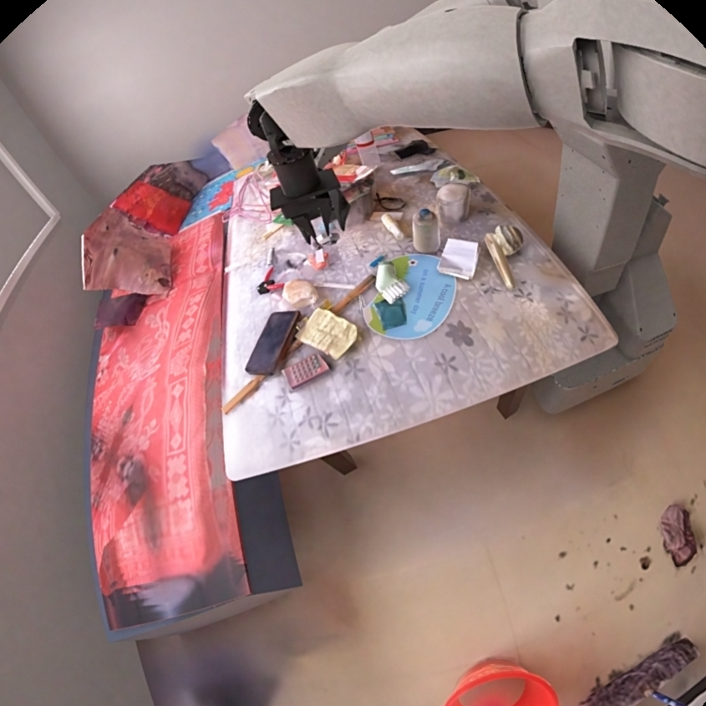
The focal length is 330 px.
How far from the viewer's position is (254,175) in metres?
1.22

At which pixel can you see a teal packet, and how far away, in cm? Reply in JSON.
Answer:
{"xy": [388, 320], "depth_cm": 64.6}

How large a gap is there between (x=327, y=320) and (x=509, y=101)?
542mm

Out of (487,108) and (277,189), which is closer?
(487,108)

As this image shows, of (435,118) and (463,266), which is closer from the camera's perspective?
(435,118)

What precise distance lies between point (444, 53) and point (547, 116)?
0.263ft

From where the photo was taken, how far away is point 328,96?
23.4cm

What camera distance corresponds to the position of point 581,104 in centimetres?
12.9

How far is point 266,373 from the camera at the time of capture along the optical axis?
64.6 cm

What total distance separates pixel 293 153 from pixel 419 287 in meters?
0.39

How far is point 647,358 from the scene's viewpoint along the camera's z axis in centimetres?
79.5

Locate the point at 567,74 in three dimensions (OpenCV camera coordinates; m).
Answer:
(0.124, -0.165, 0.116)

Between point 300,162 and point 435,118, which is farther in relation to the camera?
point 300,162

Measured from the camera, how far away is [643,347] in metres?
0.73

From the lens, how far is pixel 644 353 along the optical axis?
2.522 ft

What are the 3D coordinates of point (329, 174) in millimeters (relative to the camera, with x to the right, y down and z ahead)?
(-34, -265, 444)

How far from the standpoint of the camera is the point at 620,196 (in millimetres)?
473

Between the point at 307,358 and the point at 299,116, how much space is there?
17.57 inches

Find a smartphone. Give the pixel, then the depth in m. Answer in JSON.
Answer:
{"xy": [276, 348], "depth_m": 0.671}
